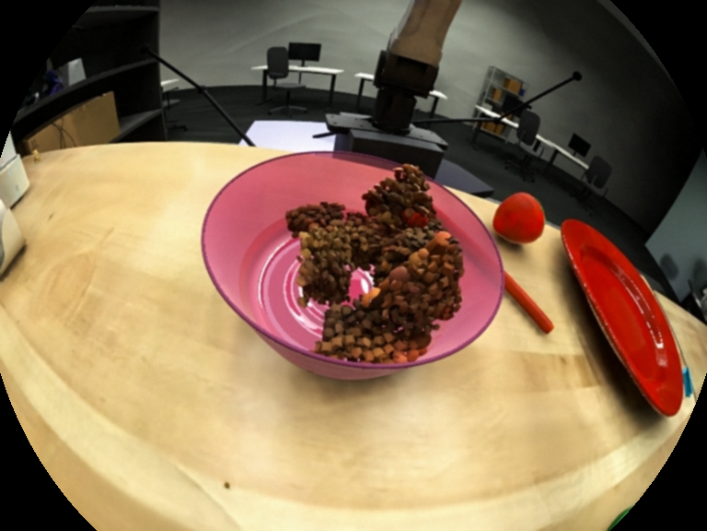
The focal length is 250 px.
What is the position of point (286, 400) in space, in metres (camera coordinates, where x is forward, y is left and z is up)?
(0.087, 0.026, -0.052)

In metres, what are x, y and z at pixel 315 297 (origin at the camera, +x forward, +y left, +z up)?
(0.108, 0.016, -0.014)

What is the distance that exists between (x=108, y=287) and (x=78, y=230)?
0.089 metres

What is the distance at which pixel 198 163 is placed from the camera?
0.196 m

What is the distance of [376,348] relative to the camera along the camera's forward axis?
0.293ft

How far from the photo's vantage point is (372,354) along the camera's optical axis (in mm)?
89

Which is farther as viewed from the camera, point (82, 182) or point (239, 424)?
point (82, 182)

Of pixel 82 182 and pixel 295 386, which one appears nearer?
pixel 295 386

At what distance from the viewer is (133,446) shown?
0.054 meters

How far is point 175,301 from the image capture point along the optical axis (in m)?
0.104

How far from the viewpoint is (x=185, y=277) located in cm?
11.4

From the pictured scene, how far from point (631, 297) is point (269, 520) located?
42.7 centimetres

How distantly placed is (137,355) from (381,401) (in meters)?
0.110

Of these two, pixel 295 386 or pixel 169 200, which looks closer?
pixel 295 386

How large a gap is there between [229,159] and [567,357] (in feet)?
1.053

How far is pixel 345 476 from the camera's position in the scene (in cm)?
7.0

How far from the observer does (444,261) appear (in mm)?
87
